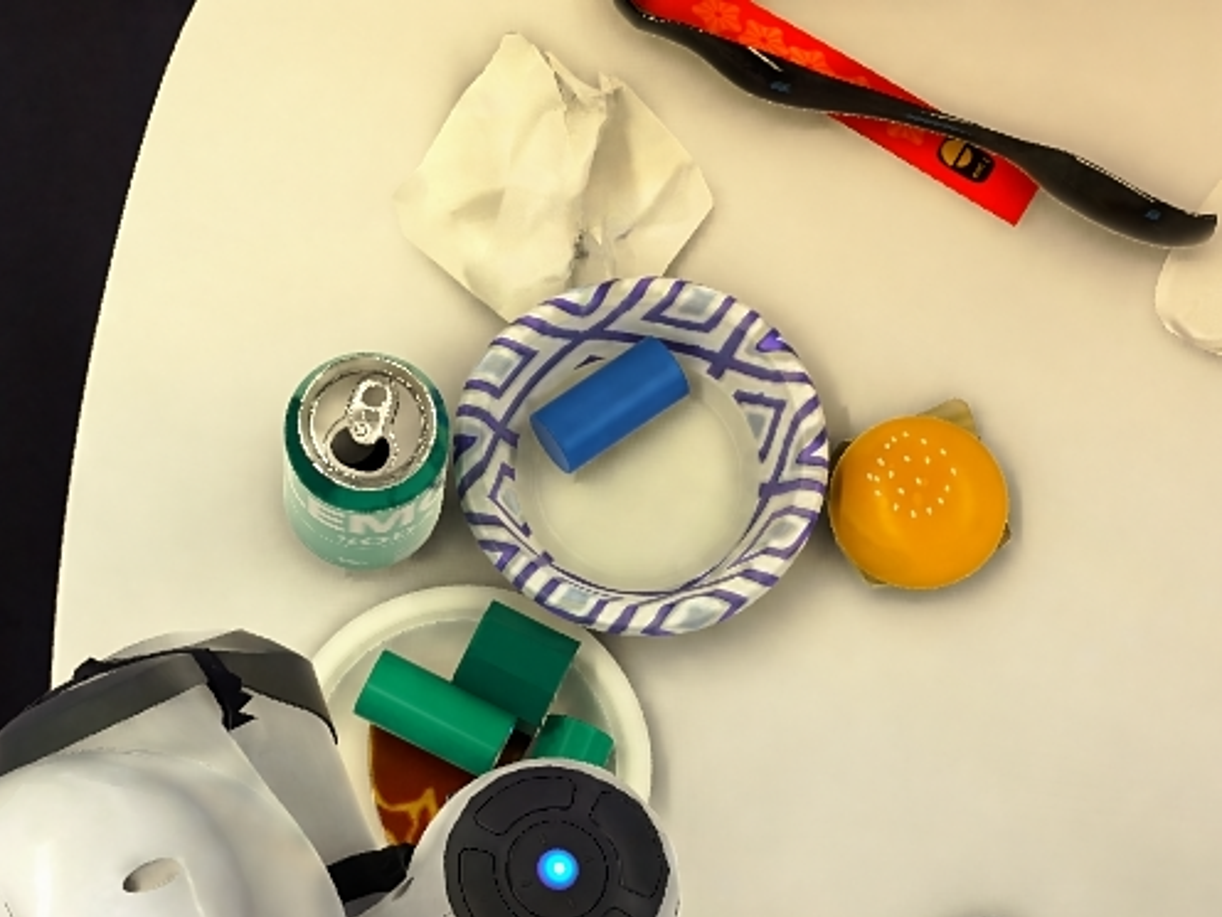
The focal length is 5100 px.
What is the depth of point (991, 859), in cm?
207.4
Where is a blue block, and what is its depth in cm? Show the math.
Pixel: (649, 363)
Opposite edges: (544, 448), (676, 360)
Span in pixels = √((676 - 544)² + (448 - 360)²) = 159 px
True span ≈ 6.5 cm
Distance from the camera = focal length × true span / span in pixels = 5100 × 6.5 / 159 = 208.5 cm
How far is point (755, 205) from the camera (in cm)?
212.7
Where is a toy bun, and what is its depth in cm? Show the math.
Pixel: (895, 521)
Opposite edges: (830, 502), (1007, 502)
Span in pixels = 1007 - 830 = 177 px
True span ≈ 7.2 cm
Distance from the camera = focal length × true span / span in pixels = 5100 × 7.2 / 177 = 207.5 cm
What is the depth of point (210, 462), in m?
2.11
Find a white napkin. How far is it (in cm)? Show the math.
Pixel: (540, 168)
Opposite edges: (479, 298), (630, 91)
Span in pixels = √((630 - 479)² + (298 - 91)²) = 256 px
True span ≈ 11.0 cm
Distance from the camera = focal length × true span / span in pixels = 5100 × 11.0 / 256 = 219.1 cm
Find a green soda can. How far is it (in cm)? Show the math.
Pixel: (333, 464)
Opposite edges: (283, 460), (447, 460)
Span in pixels = 447 - 283 = 164 px
True span ≈ 6.4 cm
Distance from the camera = focal length × true span / span in pixels = 5100 × 6.4 / 164 = 199.0 cm
